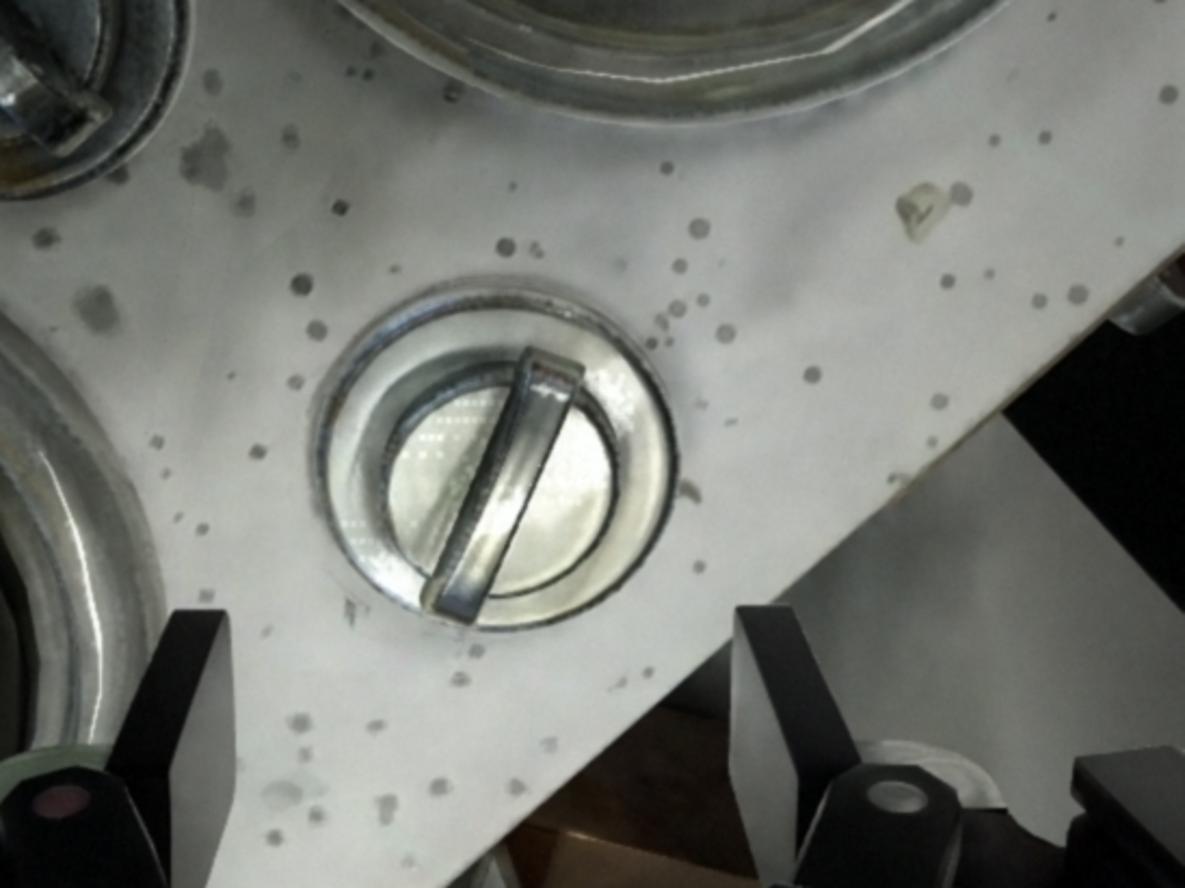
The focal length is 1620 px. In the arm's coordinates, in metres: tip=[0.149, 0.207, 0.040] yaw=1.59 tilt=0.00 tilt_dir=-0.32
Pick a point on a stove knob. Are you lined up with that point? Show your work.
Stove knob: pixel (522, 452)
Going straight down, the gripper lands at: (486, 517)
Offset right in the image: about 0.004 m
Offset up in the image: about 0.009 m
Image right, in the arm's axes = (cos(yaw), sin(yaw)) = (cos(1.59), sin(1.59)) = (-0.019, 1.000)
Image up, in the arm's axes = (-sin(yaw), cos(yaw)) = (-1.000, -0.019)
Move = offset right * image right + offset up * image up = 0.004 * (-0.019, 1.000) + 0.009 * (-1.000, -0.019) = (-0.009, 0.004) m
Goal = tip + move = (0.149, 0.207) + (-0.009, 0.004) = (0.140, 0.211) m
Length of the move = sqrt((-0.009)^2 + 0.004^2) = 0.010 m
Lined up (within 0.02 m)? 0.010 < 0.02, so yes
